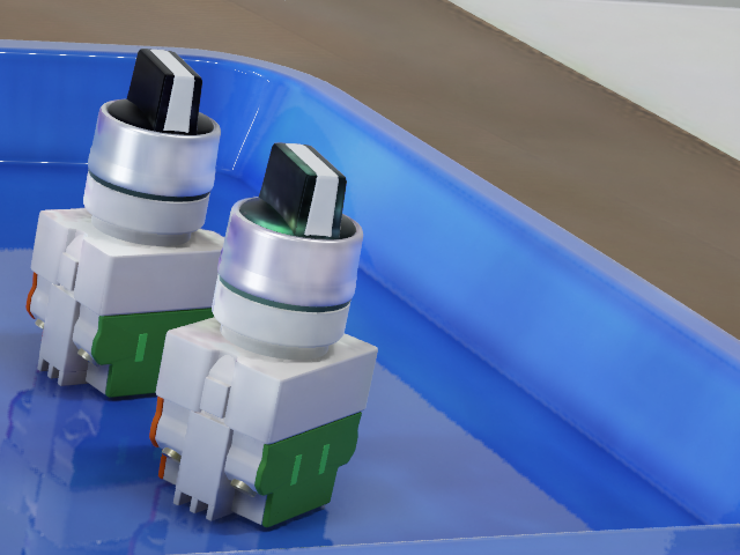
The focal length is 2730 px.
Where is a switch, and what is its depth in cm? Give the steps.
Position in the image: (249, 392)
Endpoints: (236, 513), (313, 147)
Size in the image = sqrt((313 - 236)^2 + (513 - 147)^2) = 374 px
Real size ≈ 7.7 cm
Distance from the camera = focal length * real size / size in the image = 2730 * 7.7 / 374 = 56.2 cm
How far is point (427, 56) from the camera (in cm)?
100.3
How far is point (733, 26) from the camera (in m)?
1.167
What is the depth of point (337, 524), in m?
0.572
